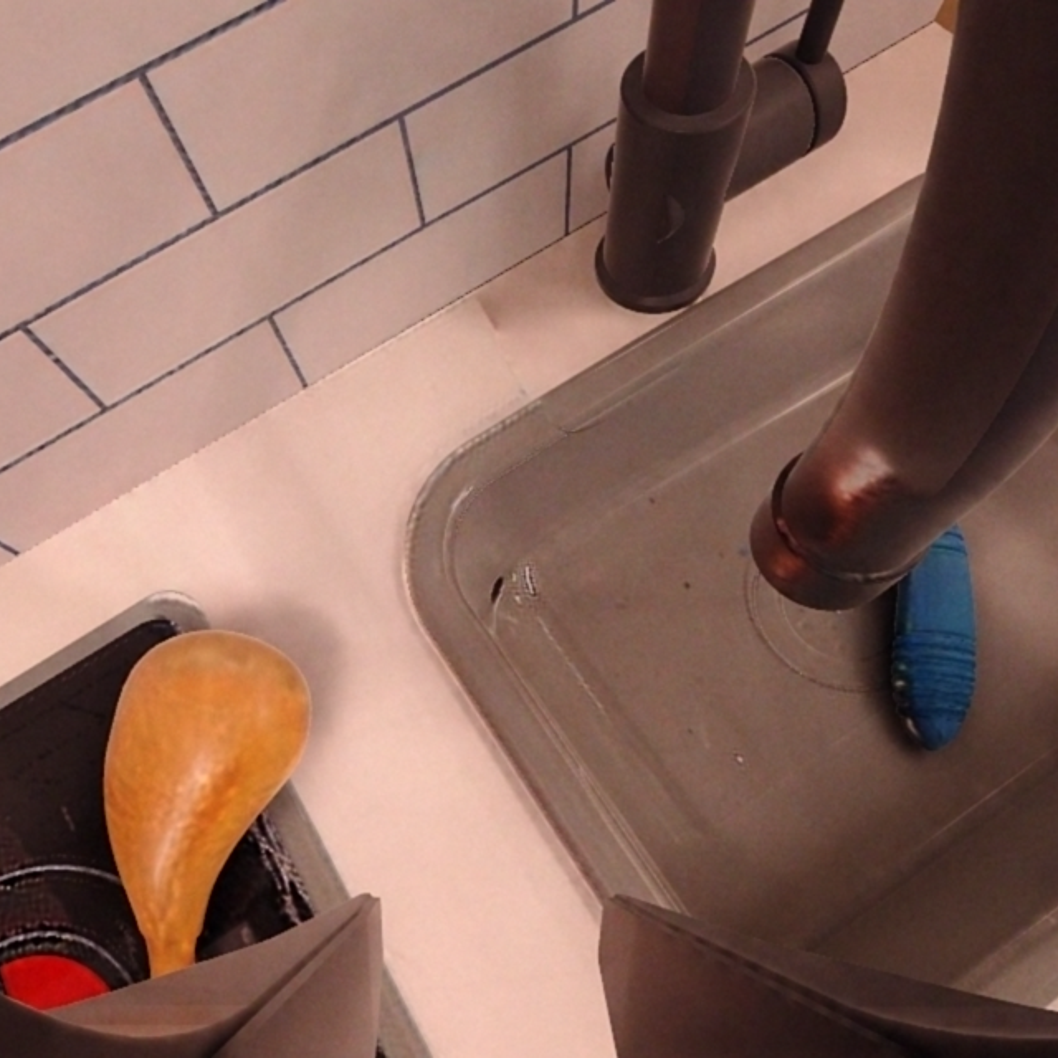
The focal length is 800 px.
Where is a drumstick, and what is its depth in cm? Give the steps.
Position in the image: (207, 734)
Edges: (106, 756), (246, 830)
Size in pixels = √((246 - 106)² + (830 - 756)²) = 158 px
True size ≈ 3.7 cm
Depth = focal length · true size / size in pixels = 800 · 3.7 / 158 = 18.7 cm
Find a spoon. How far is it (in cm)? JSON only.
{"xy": [943, 680], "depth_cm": 24.1}
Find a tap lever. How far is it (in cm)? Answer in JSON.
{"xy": [824, 19], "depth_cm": 19.6}
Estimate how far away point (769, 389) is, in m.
0.284
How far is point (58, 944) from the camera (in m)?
0.194
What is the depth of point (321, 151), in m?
0.184
